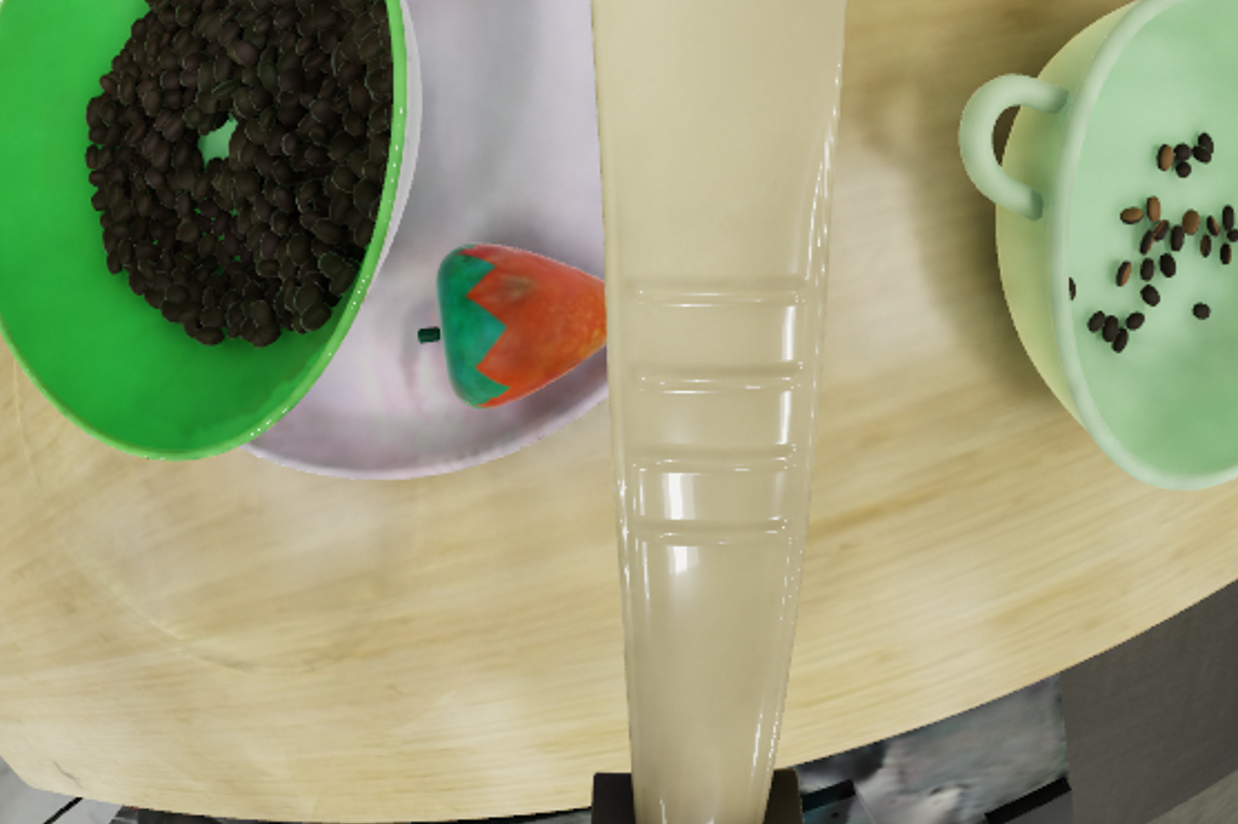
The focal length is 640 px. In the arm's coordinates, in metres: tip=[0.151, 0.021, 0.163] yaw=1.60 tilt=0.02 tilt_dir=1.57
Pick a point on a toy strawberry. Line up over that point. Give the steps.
Toy strawberry: at (516, 327)
Spot straight below the gripper: (679, 472)
Error right in the image ≈ -0.038 m
Error up in the image ≈ 0.061 m
Image right, in the arm's axes = (cos(yaw), sin(yaw)) = (cos(1.60), sin(1.60)) = (-0.029, 1.000)
Image up, in the arm's axes = (-sin(yaw), cos(yaw)) = (-1.000, -0.029)
Move = error right * image right + error up * image up = -0.038 * (-0.029, 1.000) + 0.061 * (-1.000, -0.029) = (-0.060, -0.040) m
Goal = tip + move = (0.151, 0.021) + (-0.060, -0.040) = (0.091, -0.019) m
Length of the move = sqrt((-0.060)^2 + (-0.040)^2) = 0.072 m
Lined up already (within 0.02 m)? 0.072 >= 0.02, so no
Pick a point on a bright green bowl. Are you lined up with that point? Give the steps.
Bright green bowl: at (192, 61)
Spot straight below the gripper: (679, 472)
Error right in the image ≈ -0.142 m
Error up in the image ≈ 0.144 m
Image right, in the arm's axes = (cos(yaw), sin(yaw)) = (cos(1.60), sin(1.60)) = (-0.029, 1.000)
Image up, in the arm's axes = (-sin(yaw), cos(yaw)) = (-1.000, -0.029)
Move = error right * image right + error up * image up = -0.142 * (-0.029, 1.000) + 0.144 * (-1.000, -0.029) = (-0.140, -0.146) m
Goal = tip + move = (0.151, 0.021) + (-0.140, -0.146) = (0.011, -0.125) m
Length of the move = sqrt((-0.140)^2 + (-0.146)^2) = 0.202 m
Lined up (within 0.02 m)? 0.202 >= 0.02, so no
